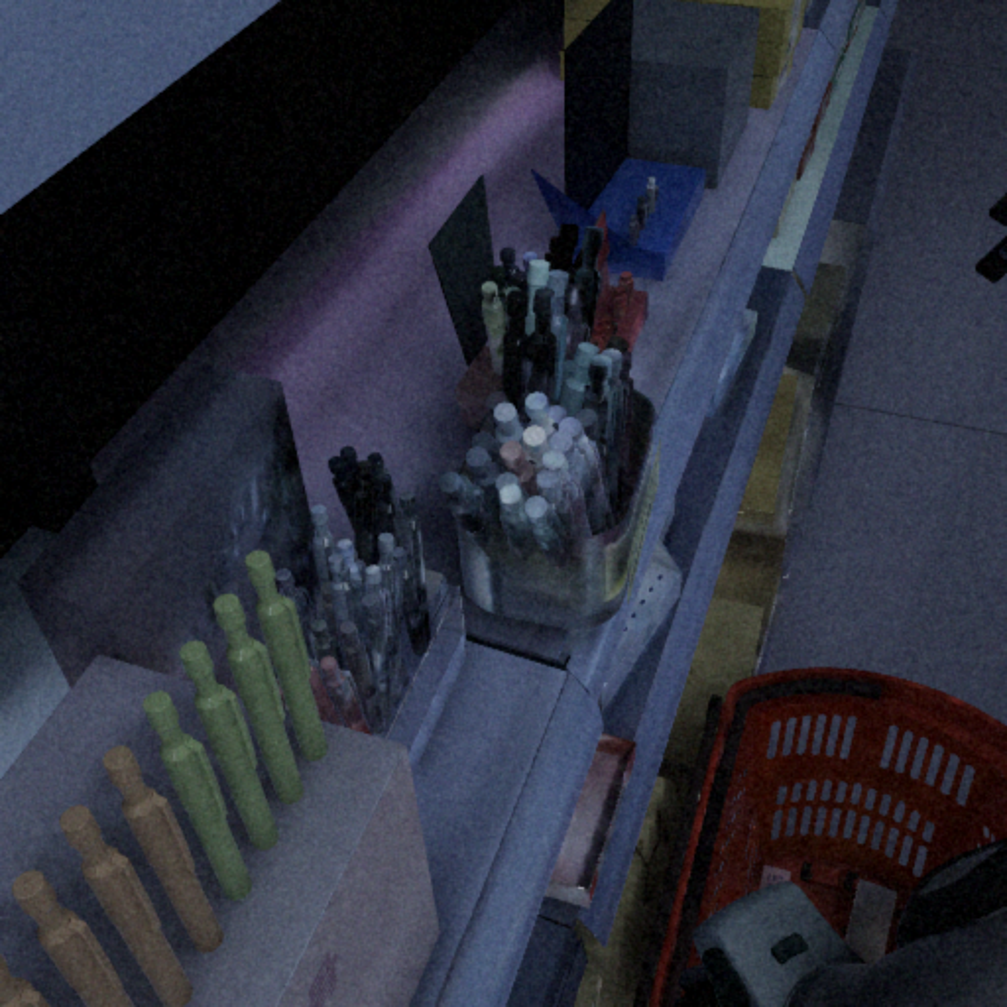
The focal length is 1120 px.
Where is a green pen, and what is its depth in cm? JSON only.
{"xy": [227, 858], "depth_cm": 34.0}
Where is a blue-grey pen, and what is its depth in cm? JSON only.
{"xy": [321, 530], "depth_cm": 50.0}
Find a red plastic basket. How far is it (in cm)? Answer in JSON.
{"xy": [882, 703], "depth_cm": 121.4}
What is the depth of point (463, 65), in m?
1.156
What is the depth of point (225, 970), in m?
0.339
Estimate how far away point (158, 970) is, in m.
0.316
